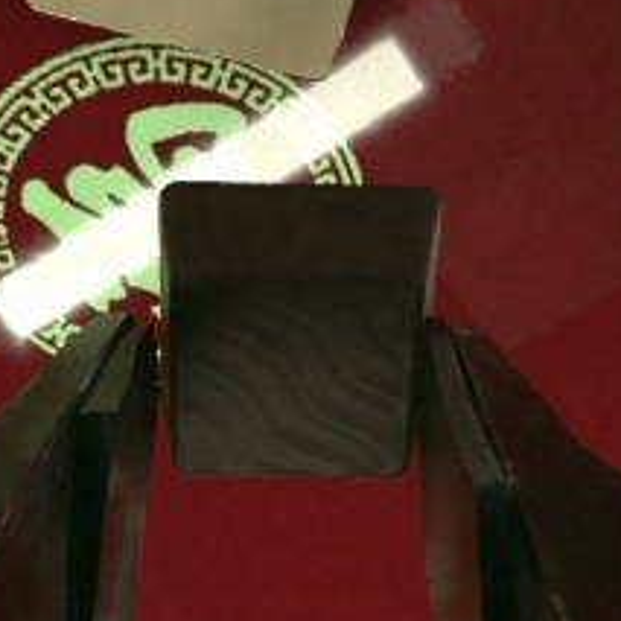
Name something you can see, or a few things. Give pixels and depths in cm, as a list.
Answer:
- dark chocolate (298, 284): 13.7 cm

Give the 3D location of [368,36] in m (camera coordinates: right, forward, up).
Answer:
(0.007, 0.190, 0.035)

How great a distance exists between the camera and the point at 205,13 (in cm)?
17.4

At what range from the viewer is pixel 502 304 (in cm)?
21.4

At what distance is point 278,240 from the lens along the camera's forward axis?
0.459ft

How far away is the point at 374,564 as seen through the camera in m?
0.242

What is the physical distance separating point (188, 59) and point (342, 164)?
0.083 ft

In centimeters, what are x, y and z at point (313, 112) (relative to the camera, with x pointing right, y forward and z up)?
(0.0, 19.6, 2.6)

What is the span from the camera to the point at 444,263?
21.0 centimetres

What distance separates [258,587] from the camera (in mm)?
245

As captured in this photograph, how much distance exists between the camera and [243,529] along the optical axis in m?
0.238

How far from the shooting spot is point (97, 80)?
194mm
